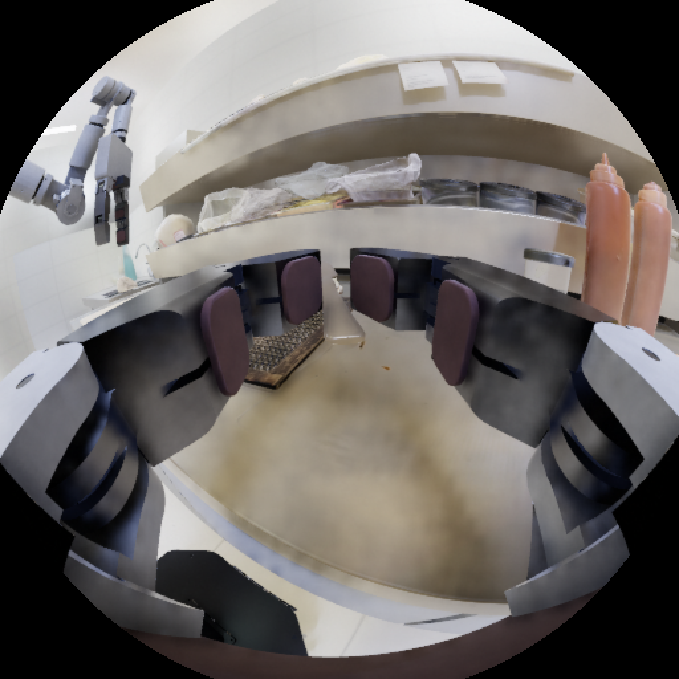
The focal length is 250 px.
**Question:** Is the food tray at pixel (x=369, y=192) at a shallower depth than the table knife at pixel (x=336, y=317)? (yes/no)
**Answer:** no

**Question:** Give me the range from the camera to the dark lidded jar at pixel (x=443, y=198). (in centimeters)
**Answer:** 34.8 cm

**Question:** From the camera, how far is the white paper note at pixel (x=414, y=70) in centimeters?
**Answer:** 23.4 cm

